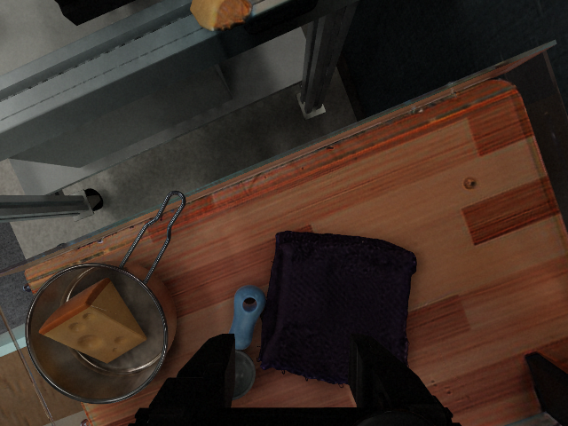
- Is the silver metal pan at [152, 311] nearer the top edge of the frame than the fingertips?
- yep
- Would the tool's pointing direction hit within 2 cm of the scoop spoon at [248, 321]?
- nope
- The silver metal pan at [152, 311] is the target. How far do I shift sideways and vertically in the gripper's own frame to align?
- 10.7 cm to the left, 1.6 cm down
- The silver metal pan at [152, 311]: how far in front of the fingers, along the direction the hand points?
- 9.2 cm
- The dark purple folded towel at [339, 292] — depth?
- 20.8 cm
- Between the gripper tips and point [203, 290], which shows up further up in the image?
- point [203, 290]
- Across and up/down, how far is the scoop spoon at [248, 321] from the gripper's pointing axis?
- 3.0 cm to the left, 1.6 cm down
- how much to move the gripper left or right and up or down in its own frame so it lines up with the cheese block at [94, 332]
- 13.8 cm to the left, 2.2 cm down
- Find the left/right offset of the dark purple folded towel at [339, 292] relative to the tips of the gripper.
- 3.6 cm to the right
